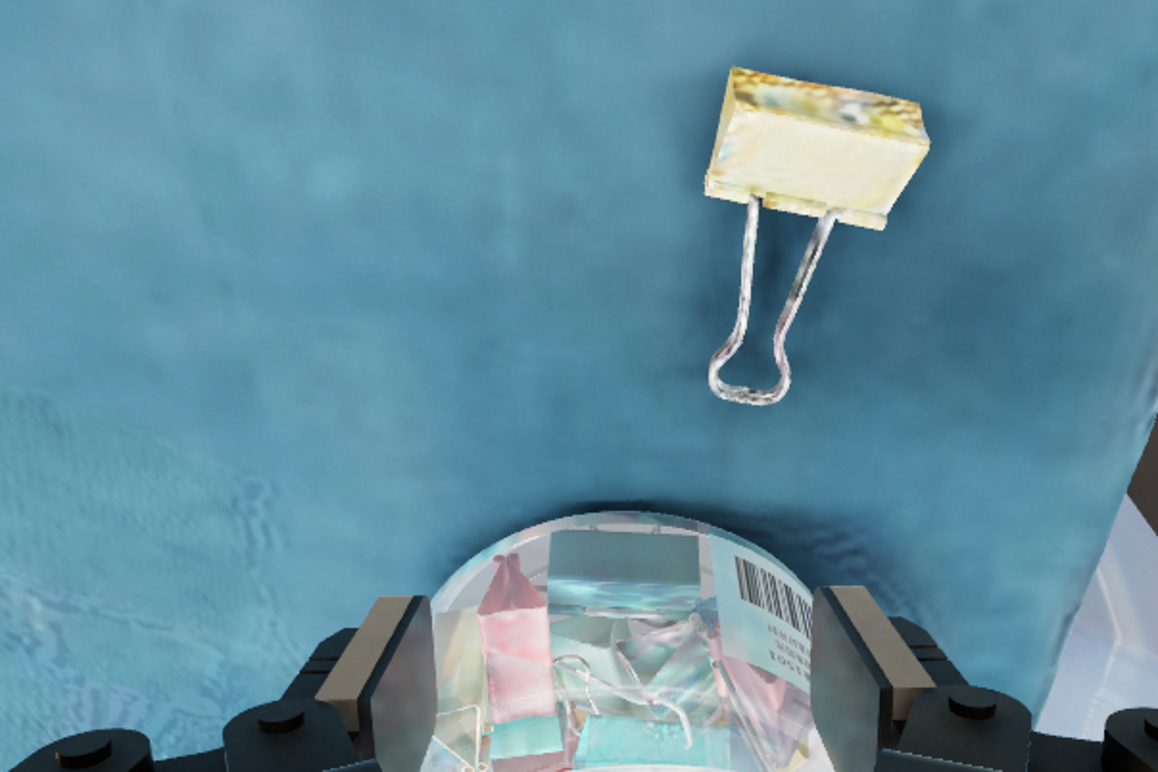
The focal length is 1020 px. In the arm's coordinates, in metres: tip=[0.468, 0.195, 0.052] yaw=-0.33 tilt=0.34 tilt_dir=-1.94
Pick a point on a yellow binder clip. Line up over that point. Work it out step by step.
Yellow binder clip: at (792, 144)
Going straight down, the gripper lands at: (621, 426)
Error right in the picture ≈ 0.028 m
Error up in the picture ≈ 0.059 m
Picture right, in the arm's axes = (cos(yaw), sin(yaw)) = (cos(-0.33), sin(-0.33)) = (0.946, -0.324)
Picture up, in the arm's axes = (-sin(yaw), cos(yaw)) = (0.324, 0.946)
Move = error right · picture right + error up · picture up = 0.028 · (0.946, -0.324) + 0.059 · (0.324, 0.946) = (0.046, 0.047) m
New position = tip + move = (0.468, 0.195) + (0.046, 0.047) = (0.514, 0.242) m
Distance to move = √(0.046² + 0.047²) = 0.066 m
Lined up before moving (within 0.02 m)? 0.066 ≥ 0.02, so no
